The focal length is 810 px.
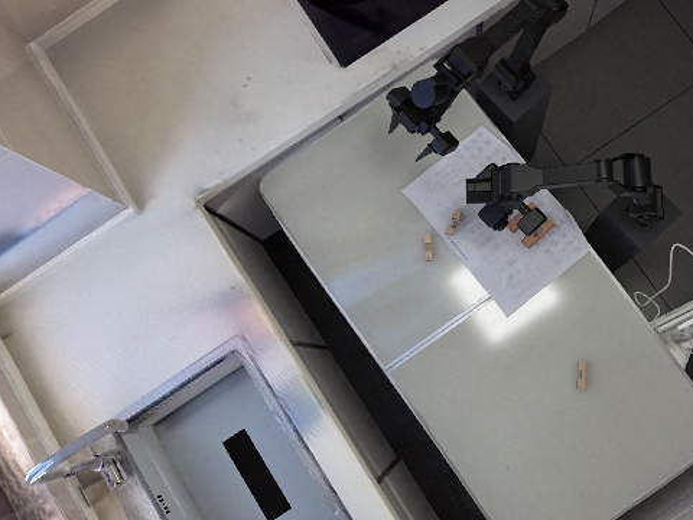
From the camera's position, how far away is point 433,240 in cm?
206.8

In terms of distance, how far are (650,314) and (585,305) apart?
0.76 m

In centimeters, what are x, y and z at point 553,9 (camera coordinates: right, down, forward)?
(43.5, -52.6, 168.3)

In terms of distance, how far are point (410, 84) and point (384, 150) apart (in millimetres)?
193

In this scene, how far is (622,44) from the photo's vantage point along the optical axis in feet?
9.05

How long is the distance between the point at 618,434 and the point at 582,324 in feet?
0.91

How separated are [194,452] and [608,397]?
107.9 centimetres

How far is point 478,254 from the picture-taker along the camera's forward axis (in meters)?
2.04

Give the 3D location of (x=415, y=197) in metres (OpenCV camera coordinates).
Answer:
(0.178, -0.163, 2.090)

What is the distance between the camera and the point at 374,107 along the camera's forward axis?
84.47 inches

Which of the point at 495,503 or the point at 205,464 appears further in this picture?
the point at 205,464

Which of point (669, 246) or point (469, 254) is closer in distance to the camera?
point (469, 254)

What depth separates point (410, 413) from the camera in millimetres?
2702

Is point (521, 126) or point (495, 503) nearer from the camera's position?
point (495, 503)

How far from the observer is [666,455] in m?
1.91

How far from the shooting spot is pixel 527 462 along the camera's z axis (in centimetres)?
195.2

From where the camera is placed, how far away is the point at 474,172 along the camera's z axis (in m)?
2.08
